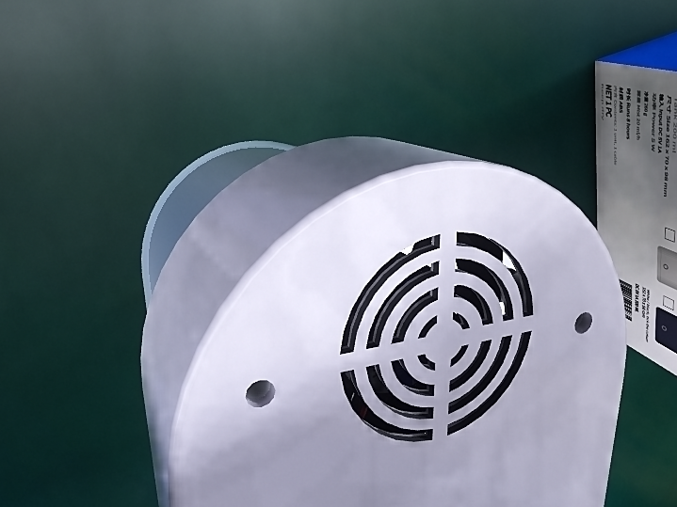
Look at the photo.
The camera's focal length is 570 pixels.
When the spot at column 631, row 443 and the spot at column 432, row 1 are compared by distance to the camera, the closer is the spot at column 432, row 1.
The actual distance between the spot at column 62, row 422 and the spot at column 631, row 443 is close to 40.0 cm.
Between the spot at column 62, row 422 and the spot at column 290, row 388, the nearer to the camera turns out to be the spot at column 290, row 388.
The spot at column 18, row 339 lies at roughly 23.2 cm from the camera.
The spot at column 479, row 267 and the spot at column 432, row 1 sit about 19.0 cm from each other.
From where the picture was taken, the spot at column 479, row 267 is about 9.2 cm away.
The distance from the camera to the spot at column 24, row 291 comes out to 22.7 cm.
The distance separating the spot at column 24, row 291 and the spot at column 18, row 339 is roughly 2.1 cm.
